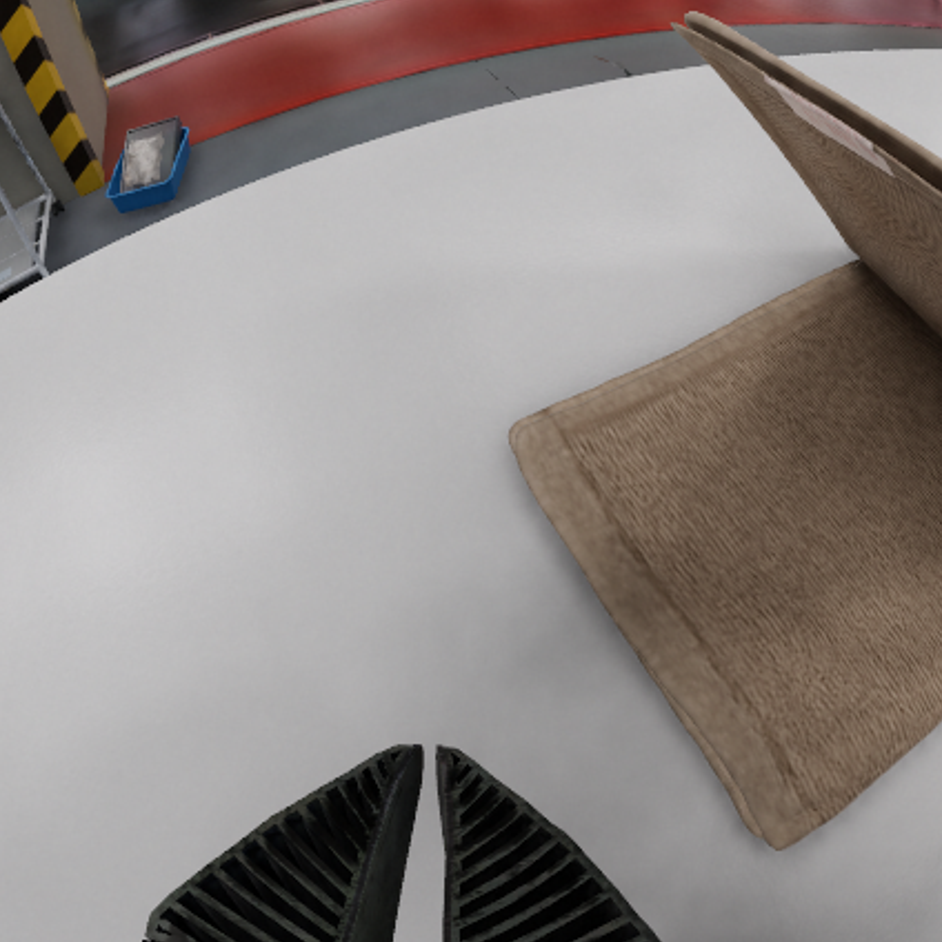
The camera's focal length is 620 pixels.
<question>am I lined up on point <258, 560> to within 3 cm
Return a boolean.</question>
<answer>false</answer>
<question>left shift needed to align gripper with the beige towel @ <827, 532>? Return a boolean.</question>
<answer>false</answer>
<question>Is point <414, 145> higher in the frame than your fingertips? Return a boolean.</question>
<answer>true</answer>
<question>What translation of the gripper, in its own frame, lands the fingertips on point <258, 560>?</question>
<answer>left 6.5 cm, down 2.0 cm, forward 9.0 cm</answer>
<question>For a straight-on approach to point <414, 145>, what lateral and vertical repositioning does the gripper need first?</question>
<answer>left 3.1 cm, up 11.3 cm</answer>
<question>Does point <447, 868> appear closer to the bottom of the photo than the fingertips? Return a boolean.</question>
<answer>true</answer>
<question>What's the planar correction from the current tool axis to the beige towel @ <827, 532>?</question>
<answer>right 12.3 cm, down 1.2 cm</answer>
